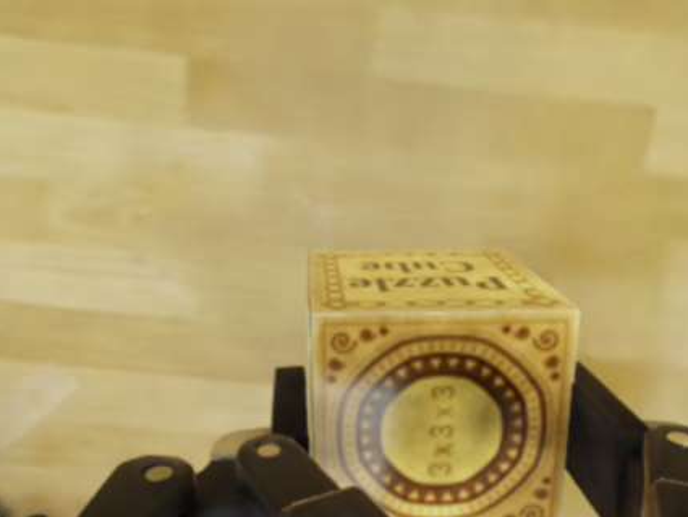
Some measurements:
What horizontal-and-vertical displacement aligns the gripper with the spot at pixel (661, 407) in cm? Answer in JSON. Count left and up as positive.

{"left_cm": -12.7, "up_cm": -6.1}

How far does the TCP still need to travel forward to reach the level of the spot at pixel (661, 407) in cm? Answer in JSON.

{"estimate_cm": 11.4}

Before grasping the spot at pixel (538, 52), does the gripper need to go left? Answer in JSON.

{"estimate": false}

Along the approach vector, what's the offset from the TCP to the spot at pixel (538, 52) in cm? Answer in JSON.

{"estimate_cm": 11.5}

